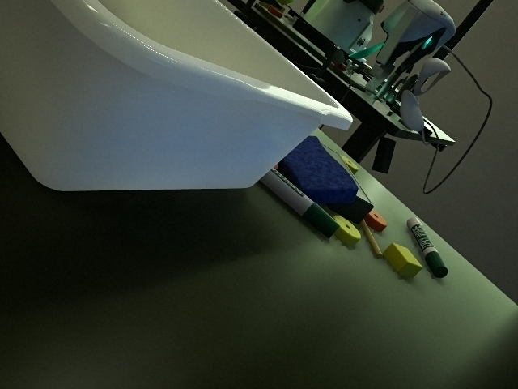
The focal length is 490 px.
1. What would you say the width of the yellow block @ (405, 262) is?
4.0 cm.
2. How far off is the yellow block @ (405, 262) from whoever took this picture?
49.0 cm.
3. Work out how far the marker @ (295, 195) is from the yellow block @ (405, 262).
13.6 cm.
